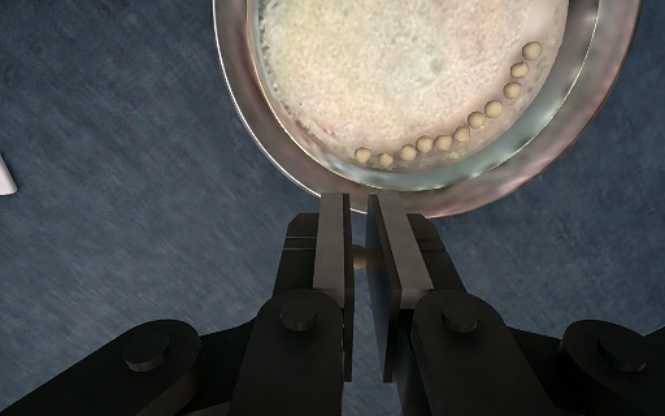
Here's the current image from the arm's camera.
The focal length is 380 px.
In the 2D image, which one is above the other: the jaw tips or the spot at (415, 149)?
the spot at (415, 149)
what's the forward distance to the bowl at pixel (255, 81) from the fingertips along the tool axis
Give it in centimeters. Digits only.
6.3
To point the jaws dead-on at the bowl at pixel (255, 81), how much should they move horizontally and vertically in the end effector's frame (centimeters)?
left by 3.3, then up by 2.6
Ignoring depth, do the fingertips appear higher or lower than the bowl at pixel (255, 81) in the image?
lower
